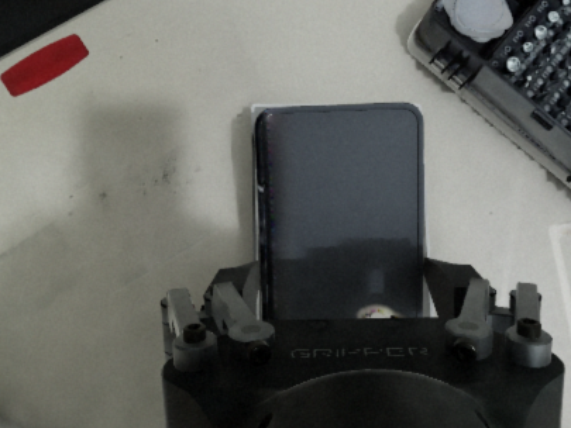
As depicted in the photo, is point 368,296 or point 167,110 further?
point 167,110

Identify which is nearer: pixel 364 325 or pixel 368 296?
pixel 364 325

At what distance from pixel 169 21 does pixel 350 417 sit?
25.4cm

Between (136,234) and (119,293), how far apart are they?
0.031 m

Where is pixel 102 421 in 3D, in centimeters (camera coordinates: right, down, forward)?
(-8.9, 10.2, 26.2)

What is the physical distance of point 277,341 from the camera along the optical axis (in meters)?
0.132

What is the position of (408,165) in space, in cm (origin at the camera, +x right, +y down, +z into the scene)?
(5.3, -2.1, 21.5)

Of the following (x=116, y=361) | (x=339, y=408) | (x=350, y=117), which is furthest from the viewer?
(x=116, y=361)

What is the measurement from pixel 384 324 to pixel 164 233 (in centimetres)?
16.1

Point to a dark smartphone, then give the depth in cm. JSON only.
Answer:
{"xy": [334, 224], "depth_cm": 22.1}

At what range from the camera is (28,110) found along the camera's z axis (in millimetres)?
275

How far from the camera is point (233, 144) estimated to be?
0.275m

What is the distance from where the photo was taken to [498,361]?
0.383 feet

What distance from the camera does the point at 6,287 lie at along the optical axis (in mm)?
267

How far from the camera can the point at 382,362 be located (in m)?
0.119

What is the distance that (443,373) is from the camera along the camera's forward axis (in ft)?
0.369

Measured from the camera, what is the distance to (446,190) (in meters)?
0.274

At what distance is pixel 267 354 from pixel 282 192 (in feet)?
0.358
